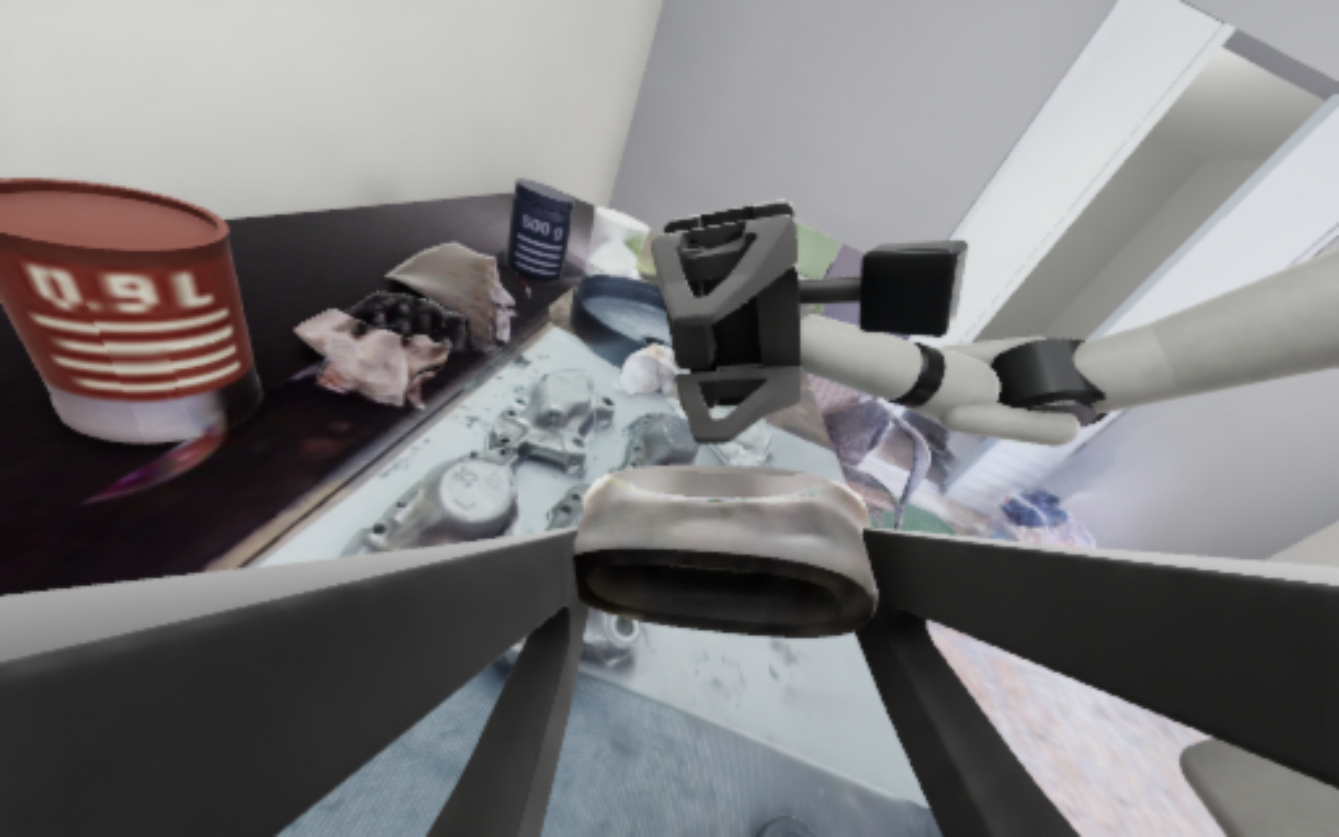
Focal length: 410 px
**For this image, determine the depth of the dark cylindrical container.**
58.3 cm

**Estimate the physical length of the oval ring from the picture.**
4.1 cm

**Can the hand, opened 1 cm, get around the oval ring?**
no

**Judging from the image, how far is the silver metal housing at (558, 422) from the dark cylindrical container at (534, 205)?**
40.5 cm

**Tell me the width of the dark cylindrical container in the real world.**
8.5 cm

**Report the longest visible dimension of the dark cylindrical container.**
13.6 cm

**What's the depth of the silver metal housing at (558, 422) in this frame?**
33.4 cm

